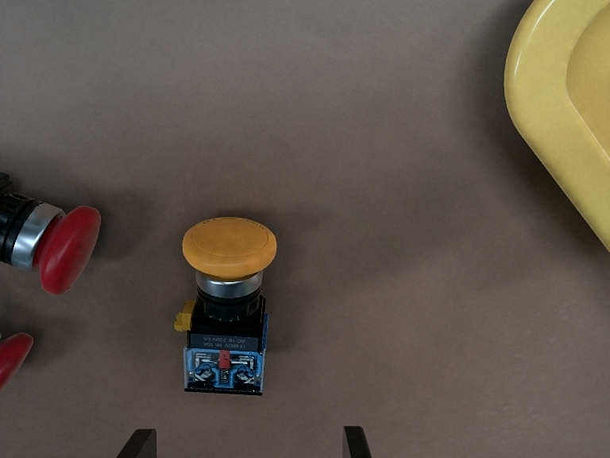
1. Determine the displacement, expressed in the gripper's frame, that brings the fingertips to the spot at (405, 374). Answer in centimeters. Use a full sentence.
In the end effector's own frame, reaching the spot at (405, 374) takes a move of 7.4 centimeters to the right, 1.2 centimeters down and 9.9 centimeters forward.
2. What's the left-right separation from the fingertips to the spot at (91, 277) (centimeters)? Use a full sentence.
The sideways correction needed to align the end effector with the spot at (91, 277) is 8.3 centimeters to the left.
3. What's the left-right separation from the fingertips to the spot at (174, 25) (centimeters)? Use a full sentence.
The sideways correction needed to align the end effector with the spot at (174, 25) is 3.2 centimeters to the left.
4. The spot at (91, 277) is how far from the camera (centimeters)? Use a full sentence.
Judging by eye, the spot at (91, 277) is 22.8 centimeters from the camera.
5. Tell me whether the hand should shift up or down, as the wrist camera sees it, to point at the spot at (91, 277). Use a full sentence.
Aiming the end effector at the spot at (91, 277) requires, in the camera image, a move up.
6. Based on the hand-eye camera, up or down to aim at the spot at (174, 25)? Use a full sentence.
To point straight at the spot at (174, 25), the robot's hand shifts in its camera picture up.
